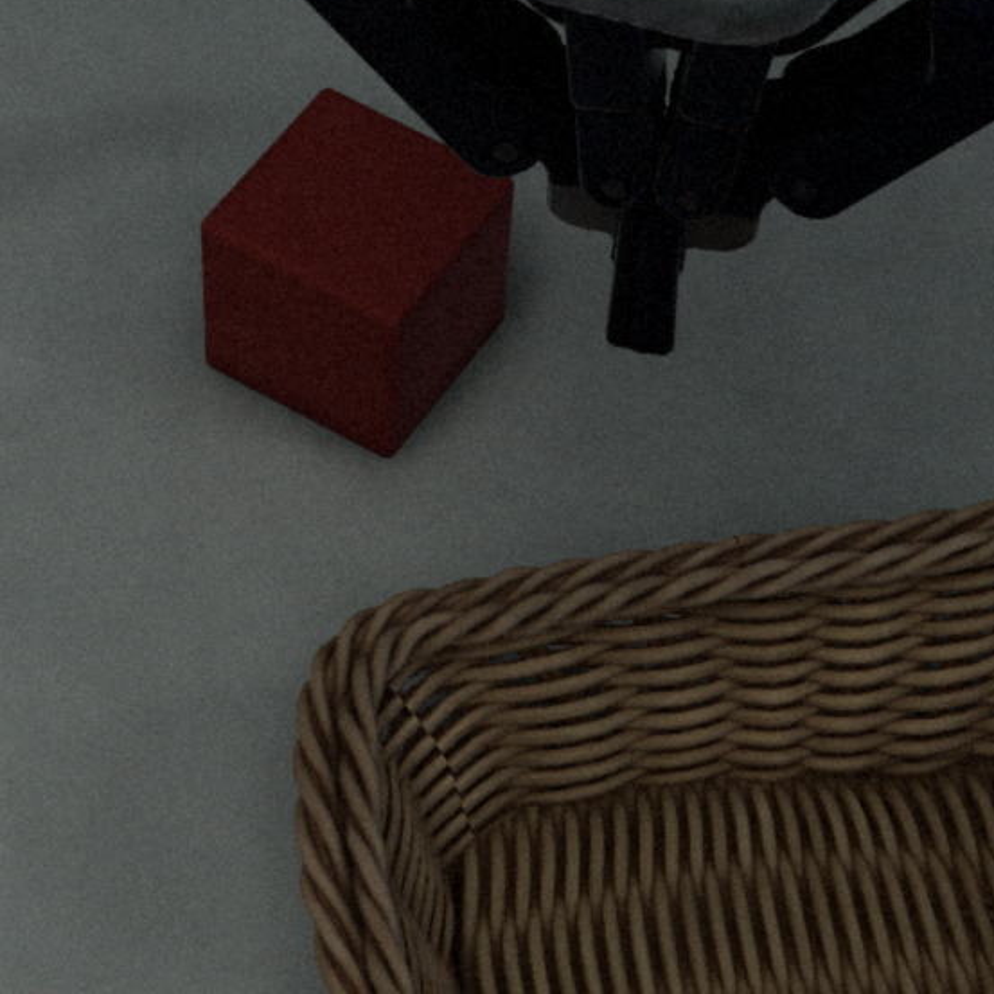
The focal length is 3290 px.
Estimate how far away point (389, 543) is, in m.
0.716
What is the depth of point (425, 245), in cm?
70.2
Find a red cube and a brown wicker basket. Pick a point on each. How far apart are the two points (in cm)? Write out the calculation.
Red cube: pixel (353, 205), depth ≈ 70.7 cm
Brown wicker basket: pixel (818, 897), depth ≈ 65.7 cm
Offset across the image ≈ 17.3 cm
Depth offset = 70.7 − 65.7 = 5.0 cm
Distance = √(offset across the image² + depth offset²) = √(17.3² + 5.0²) = 18.0 cm
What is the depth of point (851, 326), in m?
0.765
